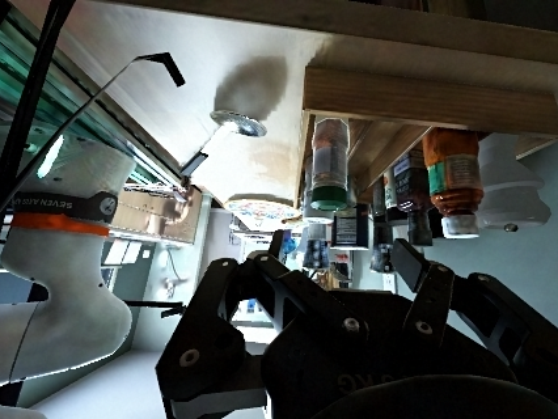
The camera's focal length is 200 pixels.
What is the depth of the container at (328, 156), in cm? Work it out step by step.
Actual size ~ 3.8 cm
Opposite edges: (313, 152), (346, 153)
Size in pixels = sqrt((346 - 313)**2 + (153 - 152)**2) = 33 px
Distance = focal length * actual size / size in pixels = 200 * 3.8 / 33 = 23.0 cm
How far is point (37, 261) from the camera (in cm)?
30.9
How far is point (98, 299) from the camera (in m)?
0.36
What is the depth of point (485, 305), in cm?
11.3
